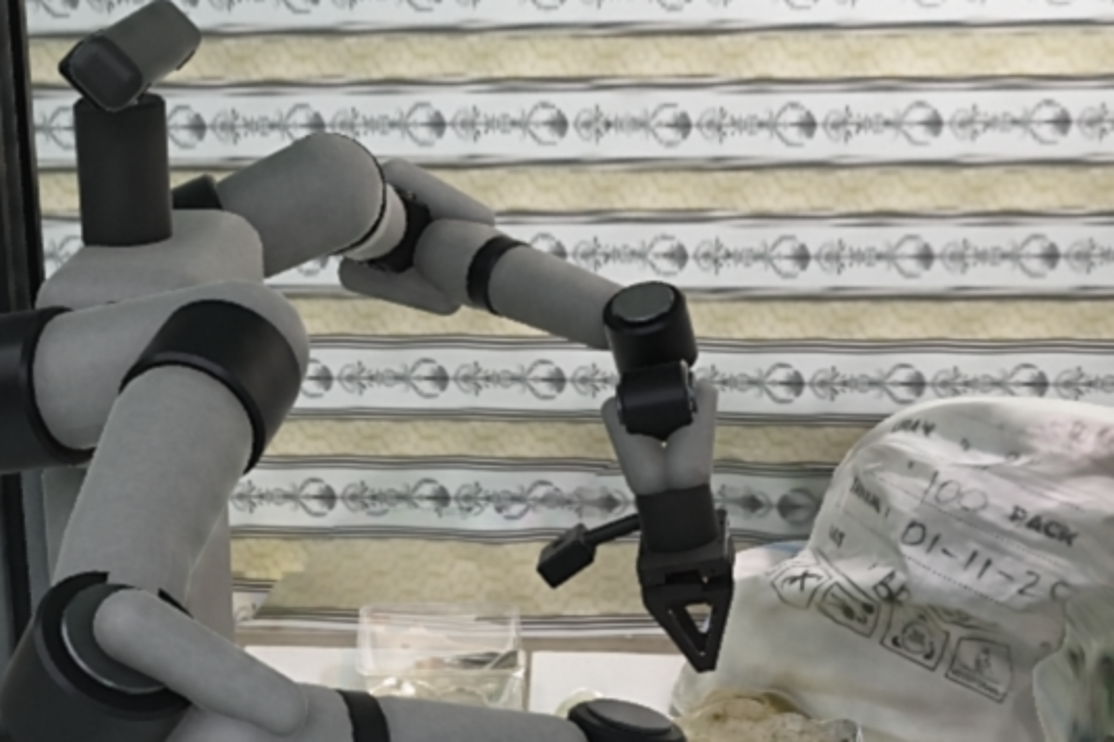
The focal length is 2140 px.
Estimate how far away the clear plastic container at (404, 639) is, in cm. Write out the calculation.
Actual size ≈ 16.3 cm
Edges: (357, 639), (521, 639)
Apparent size = 521 − 357 = 164 px
Depth = focal length × actual size ÷ apparent size = 2140 × 16.3 ÷ 164 = 212.7 cm
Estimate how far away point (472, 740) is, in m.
1.063
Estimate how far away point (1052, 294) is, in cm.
212.6
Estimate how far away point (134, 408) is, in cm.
112.9
